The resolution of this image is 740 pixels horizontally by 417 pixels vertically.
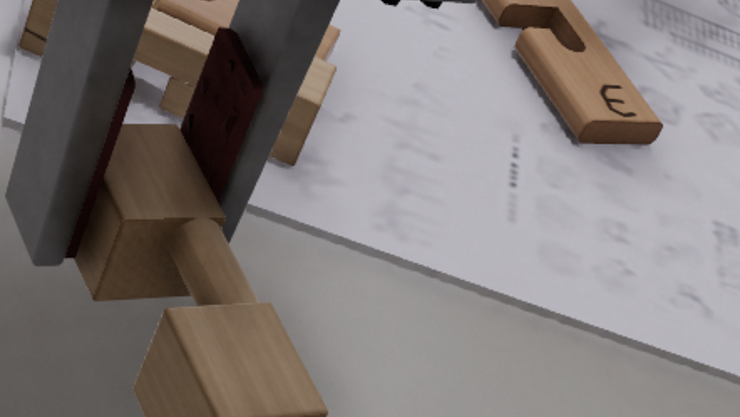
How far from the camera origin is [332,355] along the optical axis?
386 millimetres

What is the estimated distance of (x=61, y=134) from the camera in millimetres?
293

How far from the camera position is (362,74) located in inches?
18.52

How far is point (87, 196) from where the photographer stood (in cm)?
30.1

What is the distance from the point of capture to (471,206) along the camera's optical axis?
17.43 inches

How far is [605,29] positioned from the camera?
540 millimetres

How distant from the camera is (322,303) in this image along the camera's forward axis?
15.66 inches

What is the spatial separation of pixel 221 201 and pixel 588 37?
222 mm

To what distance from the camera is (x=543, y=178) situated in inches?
18.29

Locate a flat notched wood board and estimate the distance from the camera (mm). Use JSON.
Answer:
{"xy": [596, 109], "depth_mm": 483}

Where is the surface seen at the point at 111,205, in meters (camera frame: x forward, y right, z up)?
(0.299, -0.043, 0.000)

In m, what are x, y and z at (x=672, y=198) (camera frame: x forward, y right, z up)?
(0.480, 0.083, 0.003)
